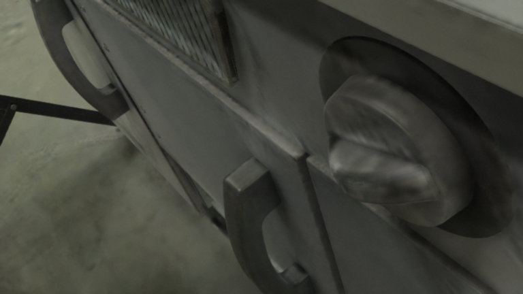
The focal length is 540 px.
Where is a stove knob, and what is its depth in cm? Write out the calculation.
Location: (378, 150)
Edges: (331, 95), (452, 216)
Apparent size = √((452 - 331)² + (216 - 95)²) = 171 px
True size ≈ 3.8 cm
Distance = focal length · true size / apparent size = 540 · 3.8 / 171 = 12.0 cm
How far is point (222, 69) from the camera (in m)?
0.195
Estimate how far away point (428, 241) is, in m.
0.157
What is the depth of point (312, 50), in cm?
14.0
